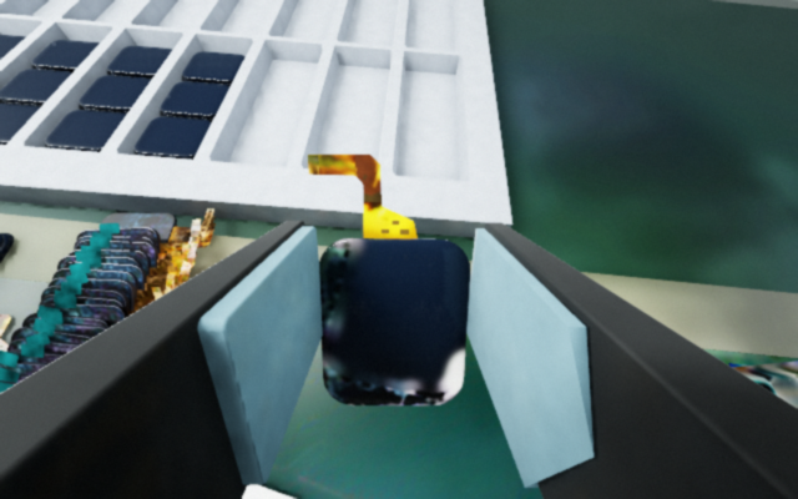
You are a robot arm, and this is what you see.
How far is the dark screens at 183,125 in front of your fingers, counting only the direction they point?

The forward offset of the dark screens at 183,125 from the gripper's fingertips along the tool axis is 7 in.

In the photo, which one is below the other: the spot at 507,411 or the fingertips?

In the photo, the spot at 507,411 is below the fingertips.

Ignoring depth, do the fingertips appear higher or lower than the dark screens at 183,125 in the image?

In the image, the fingertips appear lower than the dark screens at 183,125.

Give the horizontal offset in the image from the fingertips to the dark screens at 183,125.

The sideways correction needed to align the end effector with the dark screens at 183,125 is 6 in left.

